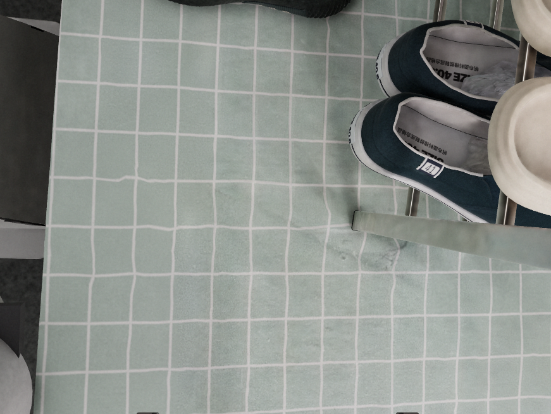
(1) Which of the two, the spot at pixel [540, 263] or the spot at pixel [78, 123], is further from the camera?
[A] the spot at pixel [540, 263]
[B] the spot at pixel [78, 123]
Solution: [B]
(2) Tell me the distance between the camera and the spot at pixel [58, 183].
[A] 47.7 centimetres
[B] 102.3 centimetres
Solution: [A]
(3) What depth does the camera see the spot at pixel [369, 340] at?
[A] 112.9 centimetres
[B] 54.0 centimetres
[C] 25.8 centimetres
Solution: [B]
(4) What's the camera depth reading for the spot at pixel [314, 309]?
[A] 30.0 centimetres
[B] 52.9 centimetres
[C] 17.1 centimetres
Solution: [B]
(5) What's the depth of the spot at pixel [427, 276] in this frame?
[A] 25.9 centimetres
[B] 54.9 centimetres
Solution: [B]
